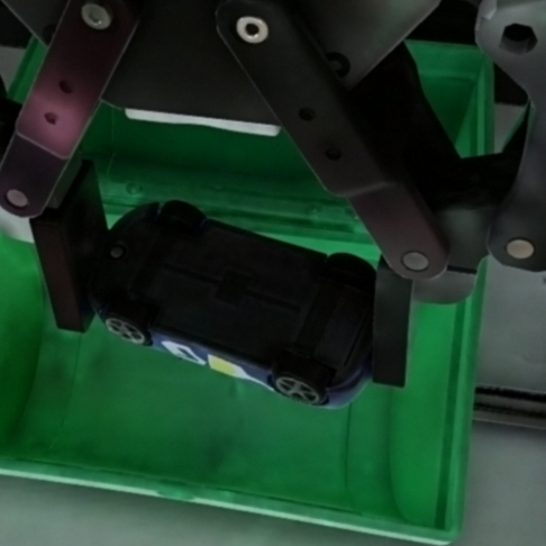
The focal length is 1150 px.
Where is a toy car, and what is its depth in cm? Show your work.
Pixel: (153, 279)
Endpoints: (216, 370), (261, 234)
Apparent span = √((261 - 216)² + (370 - 234)²) = 143 px
Actual span ≈ 3.3 cm
Distance from the camera = focal length · actual span / apparent span = 1150 · 3.3 / 143 = 26.5 cm
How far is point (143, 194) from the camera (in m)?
0.304
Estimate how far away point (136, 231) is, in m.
0.269
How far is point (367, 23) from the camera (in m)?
0.183
